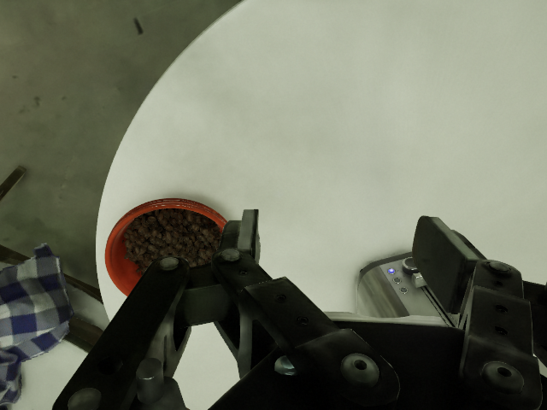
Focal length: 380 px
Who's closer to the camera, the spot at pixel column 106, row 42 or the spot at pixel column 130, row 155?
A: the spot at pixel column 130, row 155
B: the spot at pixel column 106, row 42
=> A
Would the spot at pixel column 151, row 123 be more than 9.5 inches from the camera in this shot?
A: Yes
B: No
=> A
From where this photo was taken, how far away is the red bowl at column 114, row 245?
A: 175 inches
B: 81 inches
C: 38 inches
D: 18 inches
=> D
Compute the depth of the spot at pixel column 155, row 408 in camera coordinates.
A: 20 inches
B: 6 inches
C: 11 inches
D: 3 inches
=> D
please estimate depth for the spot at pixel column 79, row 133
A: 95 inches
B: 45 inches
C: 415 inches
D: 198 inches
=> B
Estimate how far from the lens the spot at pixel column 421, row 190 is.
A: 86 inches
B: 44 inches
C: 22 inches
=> C
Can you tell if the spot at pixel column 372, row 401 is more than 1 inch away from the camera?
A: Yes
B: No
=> A
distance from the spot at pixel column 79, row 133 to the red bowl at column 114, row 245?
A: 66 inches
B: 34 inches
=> B
